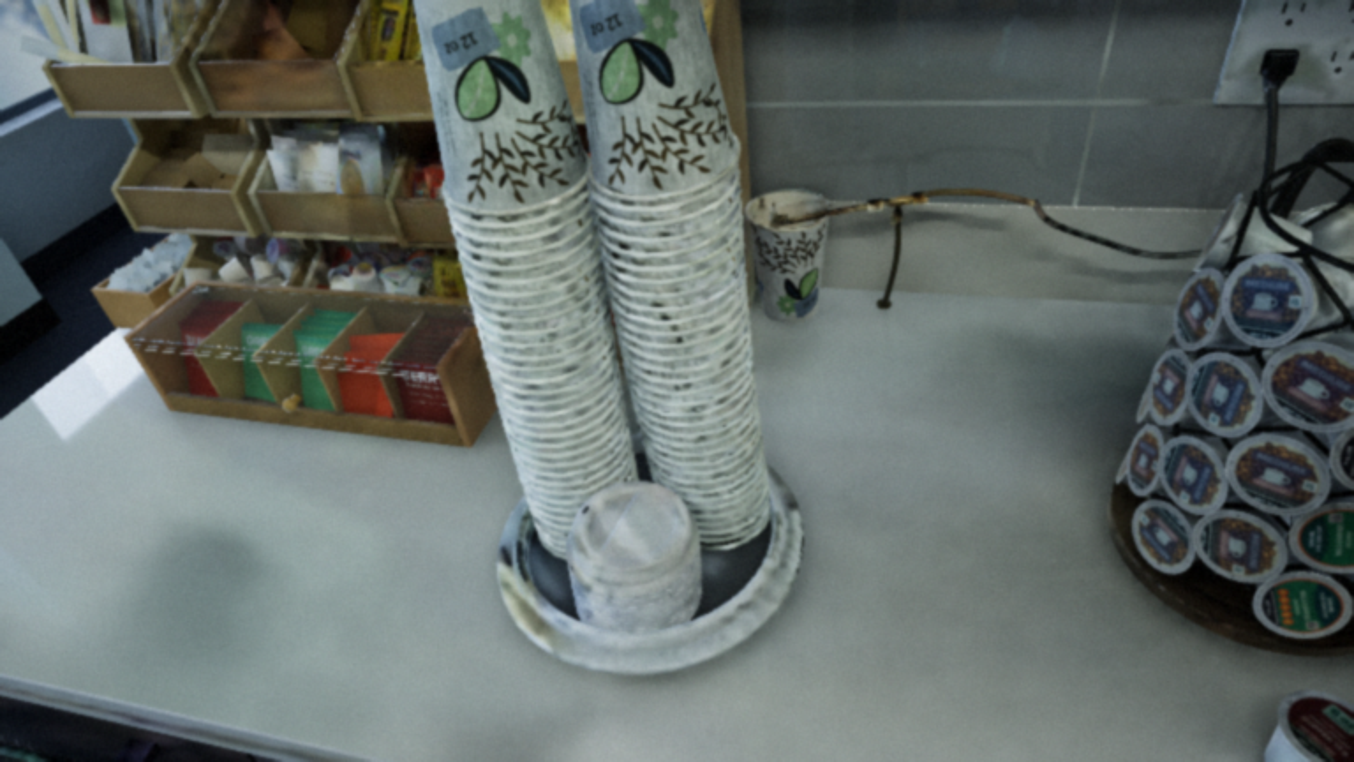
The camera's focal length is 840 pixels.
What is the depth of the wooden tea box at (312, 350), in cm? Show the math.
Physical span ≈ 14.4 cm
Edges: (307, 428), (317, 287)
Span in the image = √((317 - 307)² + (428 - 287)²) = 141 px
Distance from the camera = focal length × physical span / span in the image = 840 × 14.4 / 141 = 85.8 cm
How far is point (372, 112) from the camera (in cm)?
75.1
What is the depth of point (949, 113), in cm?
79.0
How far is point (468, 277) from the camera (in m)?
0.514
